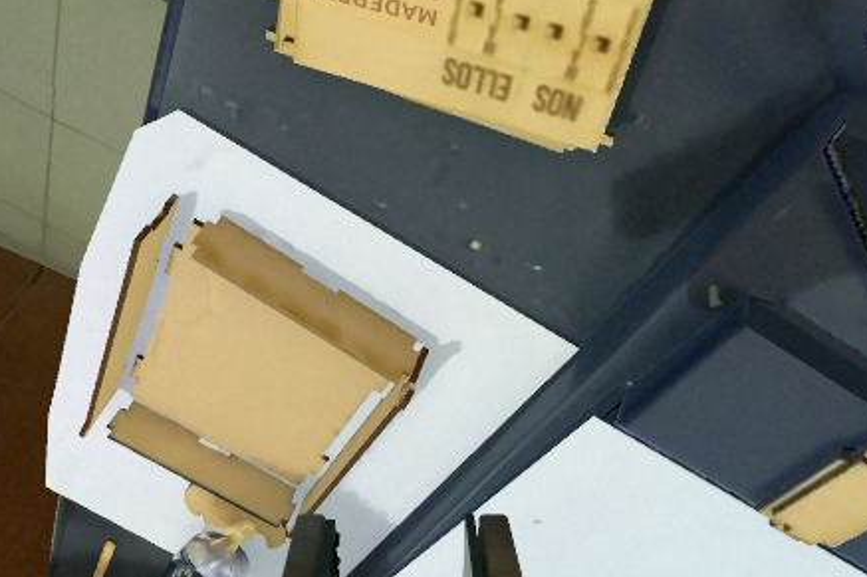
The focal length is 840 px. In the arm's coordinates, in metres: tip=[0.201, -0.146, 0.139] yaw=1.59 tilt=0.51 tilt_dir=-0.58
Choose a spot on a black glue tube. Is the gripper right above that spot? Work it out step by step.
Black glue tube: pixel (215, 564)
Spot straight below the gripper: (512, 242)
Offset right in the image: about -0.127 m
Offset up in the image: about -0.222 m
Image right, in the arm's axes = (cos(yaw), sin(yaw)) = (cos(1.59), sin(1.59)) = (-0.019, 1.000)
Image up, in the arm's axes = (-sin(yaw), cos(yaw)) = (-1.000, -0.019)
Move = offset right * image right + offset up * image up = -0.127 * (-0.019, 1.000) + (-0.222) * (-1.000, -0.019) = (0.224, -0.123) m
New position = tip + move = (0.201, -0.146) + (0.224, -0.123) = (0.425, -0.269) m
Length of the move = sqrt(0.224^2 + (-0.123)^2) = 0.256 m
Lined up (within 0.02 m)? 0.256 >= 0.02, so no
